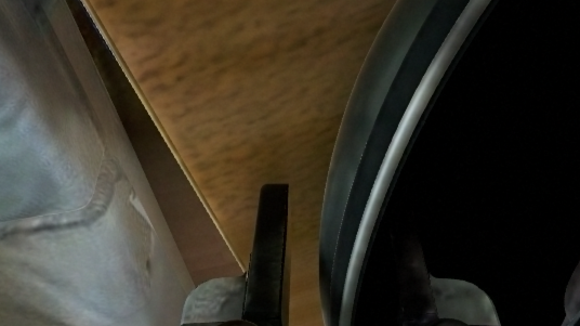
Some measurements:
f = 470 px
Estimate depth: the spot at 333,37. Answer: 10.1 cm.
When you look at this photo, can you tell me which of the two, the spot at 227,192 or the spot at 275,269, is positioned farther away from the camera that took it? Answer: The spot at 227,192.
I want to know how far the spot at 365,263 is from the camera. Answer: 8.0 cm.
Could you estimate how far the spot at 179,158 is from the camera? Answer: 11.6 cm.
What's the straight distance from the spot at 196,111 over to the spot at 179,158? Answer: 1.5 cm.
i need the depth for the spot at 196,111 Answer: 10.8 cm.
What's the depth of the spot at 171,211 in this frame? Answer: 139.3 cm.
